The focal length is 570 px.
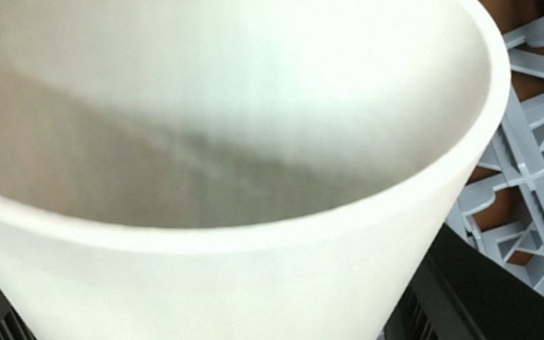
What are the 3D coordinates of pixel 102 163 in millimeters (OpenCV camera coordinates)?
(-35, -1, 116)

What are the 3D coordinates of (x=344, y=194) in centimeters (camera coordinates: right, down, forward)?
(1.5, 0.5, 11.9)

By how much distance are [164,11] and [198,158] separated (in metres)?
0.036

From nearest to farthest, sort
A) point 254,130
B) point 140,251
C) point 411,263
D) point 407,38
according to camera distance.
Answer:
point 140,251
point 411,263
point 407,38
point 254,130

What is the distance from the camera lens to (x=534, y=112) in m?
0.260

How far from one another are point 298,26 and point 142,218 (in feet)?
0.188

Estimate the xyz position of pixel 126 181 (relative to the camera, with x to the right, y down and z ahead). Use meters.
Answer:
(-0.032, 0.002, 0.124)

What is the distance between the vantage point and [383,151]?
10.4 cm

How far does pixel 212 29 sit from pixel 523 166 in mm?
121

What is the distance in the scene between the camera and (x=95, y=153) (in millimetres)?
114

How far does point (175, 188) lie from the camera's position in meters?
0.133

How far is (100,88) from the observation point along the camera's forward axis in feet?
0.355

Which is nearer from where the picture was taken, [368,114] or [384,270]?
[384,270]

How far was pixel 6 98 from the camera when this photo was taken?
8.9cm

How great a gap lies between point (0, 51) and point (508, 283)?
3.32 inches

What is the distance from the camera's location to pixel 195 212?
0.139m

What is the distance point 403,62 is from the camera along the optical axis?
0.094 meters

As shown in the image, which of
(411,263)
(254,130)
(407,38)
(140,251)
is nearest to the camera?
(140,251)

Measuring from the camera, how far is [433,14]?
8.6cm

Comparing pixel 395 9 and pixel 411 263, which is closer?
pixel 411 263

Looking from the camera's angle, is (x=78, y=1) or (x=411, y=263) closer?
(x=411, y=263)

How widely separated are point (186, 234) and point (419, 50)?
58mm
